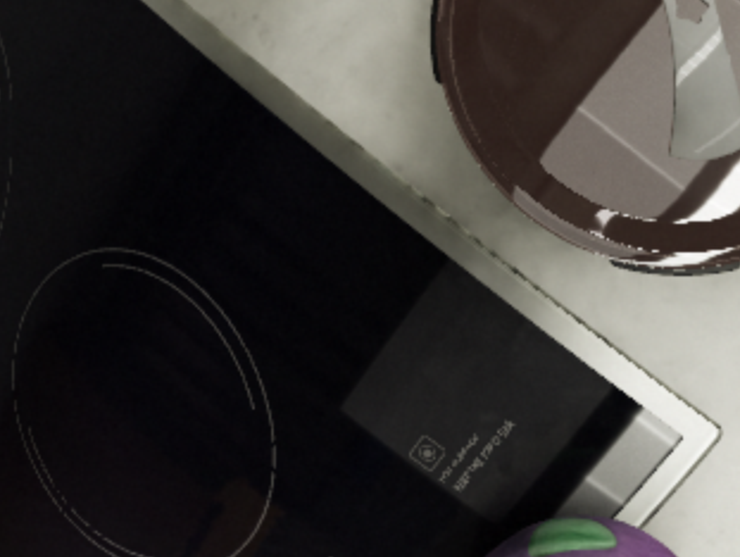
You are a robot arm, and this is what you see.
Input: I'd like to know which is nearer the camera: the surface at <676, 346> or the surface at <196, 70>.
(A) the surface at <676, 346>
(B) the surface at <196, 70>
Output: A
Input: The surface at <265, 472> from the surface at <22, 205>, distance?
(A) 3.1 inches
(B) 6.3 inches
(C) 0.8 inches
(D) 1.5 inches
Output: B
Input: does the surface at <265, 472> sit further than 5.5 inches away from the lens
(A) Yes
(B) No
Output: A
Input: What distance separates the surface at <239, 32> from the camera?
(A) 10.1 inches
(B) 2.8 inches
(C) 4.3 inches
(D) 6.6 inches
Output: A
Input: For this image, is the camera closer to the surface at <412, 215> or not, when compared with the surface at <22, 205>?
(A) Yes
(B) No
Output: A
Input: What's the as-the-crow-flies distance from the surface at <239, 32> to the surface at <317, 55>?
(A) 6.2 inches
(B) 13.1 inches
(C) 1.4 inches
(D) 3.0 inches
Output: C
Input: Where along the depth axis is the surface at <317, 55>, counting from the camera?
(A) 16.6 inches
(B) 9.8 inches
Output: B
